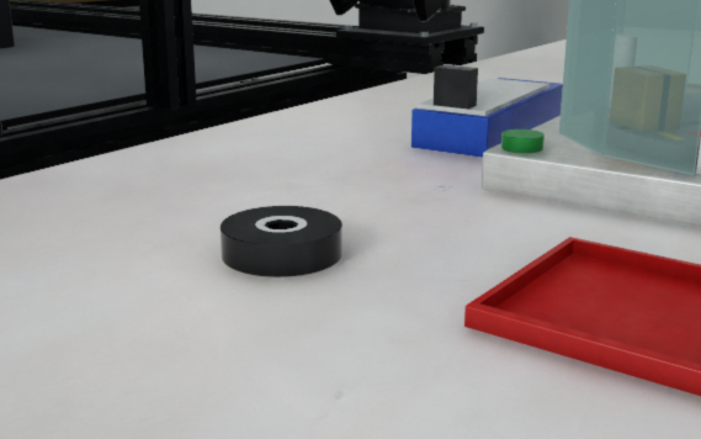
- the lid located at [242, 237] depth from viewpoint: 36.0 cm
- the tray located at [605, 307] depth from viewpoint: 32.2 cm
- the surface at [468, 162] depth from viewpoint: 53.1 cm
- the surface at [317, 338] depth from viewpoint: 30.5 cm
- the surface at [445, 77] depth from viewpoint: 53.9 cm
